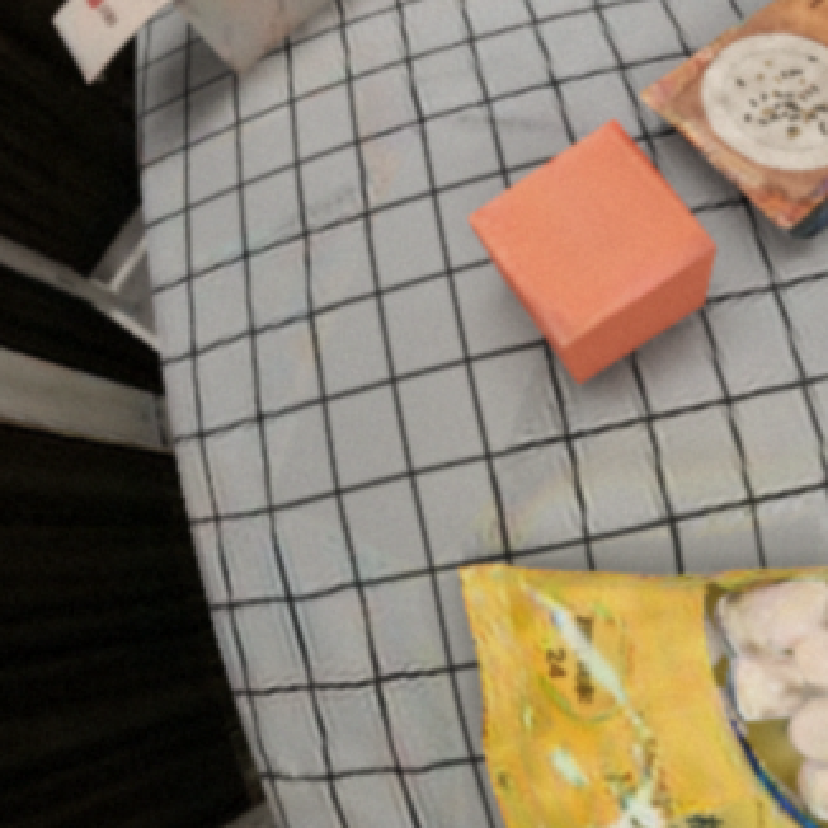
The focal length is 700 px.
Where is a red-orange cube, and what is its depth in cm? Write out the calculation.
Location: (577, 217)
Edge pixels: (520, 303), (678, 198)
Apparent span = sqrt((678 - 520)^2 + (303 - 198)^2) = 190 px
Actual span ≈ 7.5 cm
Distance = focal length * actual span / apparent span = 700 * 7.5 / 190 = 27.6 cm
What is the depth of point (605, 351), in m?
0.295
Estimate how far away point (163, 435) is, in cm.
63.3
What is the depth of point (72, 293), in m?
0.993
